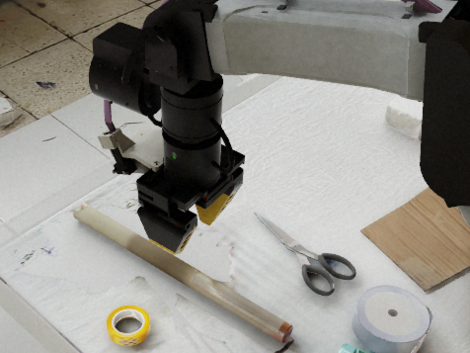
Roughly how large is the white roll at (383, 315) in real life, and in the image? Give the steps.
Real size ≈ 8.6 cm
Edge pixels: (359, 297), (421, 344)
Size in the image = √((421 - 359)² + (344 - 297)²) = 78 px
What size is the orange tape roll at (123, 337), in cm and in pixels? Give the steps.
Real size ≈ 4.8 cm
Edge pixels: (106, 325), (150, 325)
Size in the image = 150 - 106 = 44 px
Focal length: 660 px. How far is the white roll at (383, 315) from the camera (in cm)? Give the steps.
Distance = focal length × real size / size in the image = 660 × 8.6 / 78 = 72.8 cm
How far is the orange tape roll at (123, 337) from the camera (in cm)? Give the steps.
Distance = focal length × real size / size in the image = 660 × 4.8 / 44 = 72.0 cm
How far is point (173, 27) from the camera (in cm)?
52.8
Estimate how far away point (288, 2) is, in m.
0.498
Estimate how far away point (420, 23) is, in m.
0.438
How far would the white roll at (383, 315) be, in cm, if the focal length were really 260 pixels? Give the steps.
Distance = focal length × real size / size in the image = 260 × 8.6 / 78 = 28.7 cm
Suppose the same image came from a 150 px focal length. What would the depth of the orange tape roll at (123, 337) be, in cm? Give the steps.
Distance = focal length × real size / size in the image = 150 × 4.8 / 44 = 16.4 cm
